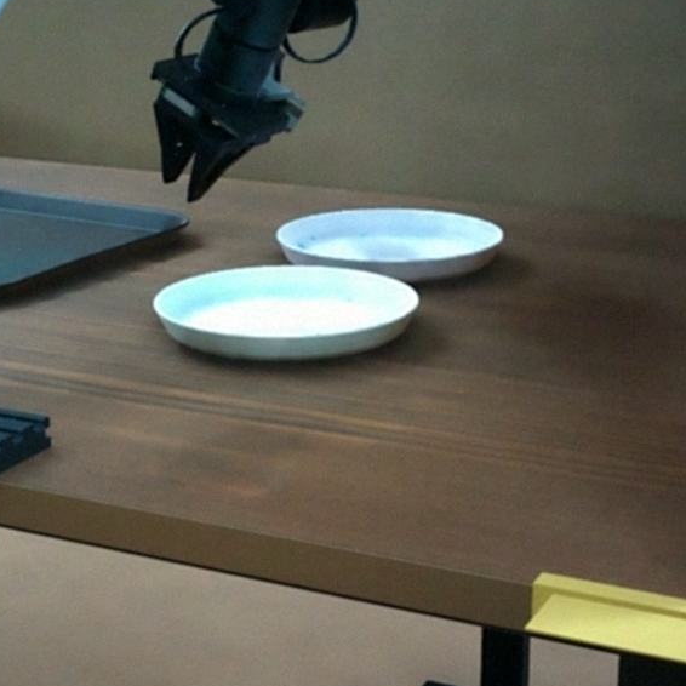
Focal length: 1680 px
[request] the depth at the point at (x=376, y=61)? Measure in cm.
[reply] 163 cm
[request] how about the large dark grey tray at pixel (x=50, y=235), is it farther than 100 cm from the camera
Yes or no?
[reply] yes
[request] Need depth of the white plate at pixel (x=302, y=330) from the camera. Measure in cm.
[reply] 117 cm
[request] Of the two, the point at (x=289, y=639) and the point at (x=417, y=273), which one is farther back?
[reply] the point at (x=289, y=639)
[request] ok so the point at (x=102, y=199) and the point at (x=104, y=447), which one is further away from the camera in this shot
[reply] the point at (x=102, y=199)
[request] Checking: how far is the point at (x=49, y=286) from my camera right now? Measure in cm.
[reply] 132 cm
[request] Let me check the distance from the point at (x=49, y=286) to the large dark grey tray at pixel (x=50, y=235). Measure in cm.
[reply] 17 cm
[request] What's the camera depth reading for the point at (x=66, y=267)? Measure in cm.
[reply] 132 cm
